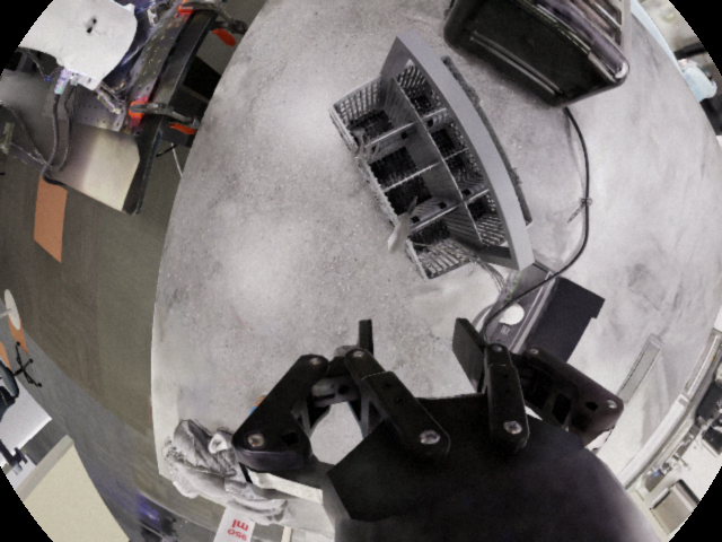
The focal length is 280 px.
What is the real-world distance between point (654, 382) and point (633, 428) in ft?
0.70

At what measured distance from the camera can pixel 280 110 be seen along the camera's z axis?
1.175ft

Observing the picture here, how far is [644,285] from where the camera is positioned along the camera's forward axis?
0.43m

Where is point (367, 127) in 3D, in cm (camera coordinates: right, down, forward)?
(0.9, -20.2, 36.2)

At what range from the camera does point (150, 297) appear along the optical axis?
144.2 cm

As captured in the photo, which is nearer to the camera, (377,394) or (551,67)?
(377,394)

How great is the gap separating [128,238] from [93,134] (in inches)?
53.79

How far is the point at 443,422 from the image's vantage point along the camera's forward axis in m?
0.08

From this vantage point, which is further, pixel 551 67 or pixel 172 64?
pixel 172 64

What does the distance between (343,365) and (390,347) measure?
343 millimetres

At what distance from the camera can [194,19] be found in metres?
0.30

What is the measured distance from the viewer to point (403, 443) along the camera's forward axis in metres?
0.07

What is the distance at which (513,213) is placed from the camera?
0.605 feet

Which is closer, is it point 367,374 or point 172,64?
point 367,374

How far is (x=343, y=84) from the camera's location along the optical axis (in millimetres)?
350

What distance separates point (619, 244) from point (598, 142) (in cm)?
21.0

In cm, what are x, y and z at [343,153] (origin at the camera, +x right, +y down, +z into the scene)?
(-2.5, -16.7, 37.6)
